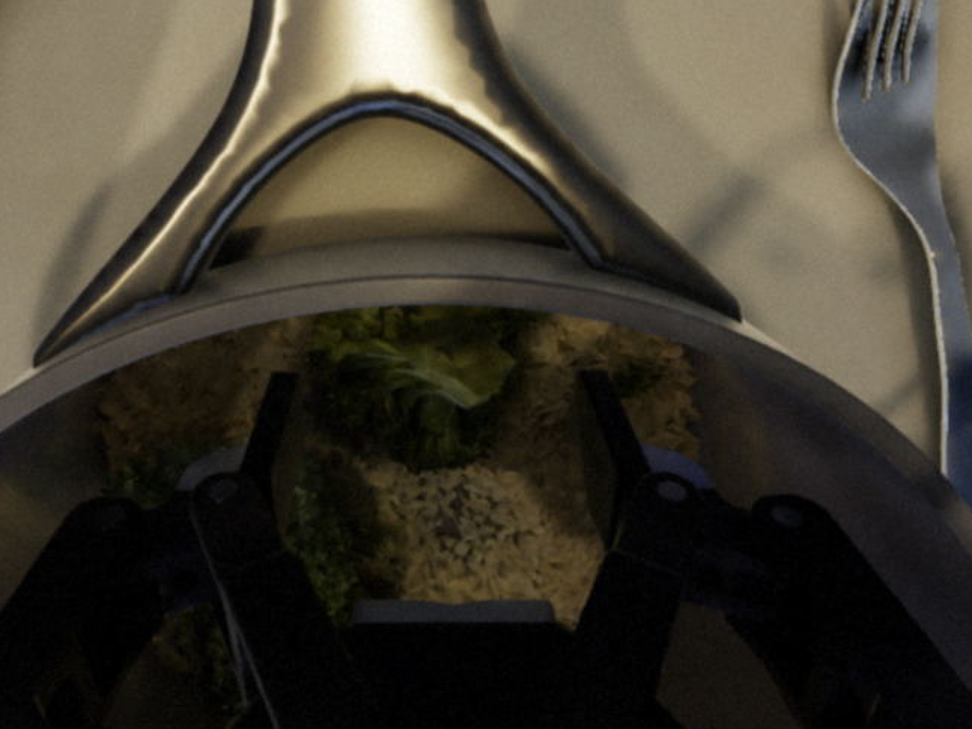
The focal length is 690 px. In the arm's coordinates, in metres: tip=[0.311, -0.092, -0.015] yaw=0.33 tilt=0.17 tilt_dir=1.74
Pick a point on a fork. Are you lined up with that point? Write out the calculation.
Fork: at (889, 139)
Where the gripper would land: (433, 353)
Error right in the image ≈ 0.130 m
Error up in the image ≈ 0.059 m
Image right, in the arm's axes = (cos(yaw), sin(yaw)) = (cos(0.33), sin(0.33)) = (0.946, 0.324)
Image up, in the arm's axes = (-sin(yaw), cos(yaw)) = (-0.324, 0.946)
Move = error right × image right + error up × image up = 0.130 × (0.946, 0.324) + 0.059 × (-0.324, 0.946) = (0.104, 0.098) m
Target = tip + move = (0.311, -0.092) + (0.104, 0.098) = (0.415, 0.006) m
Length of the move = √(0.104² + 0.098²) = 0.143 m
Lined up (within 0.02 m)? 0.143 ≥ 0.02, so no
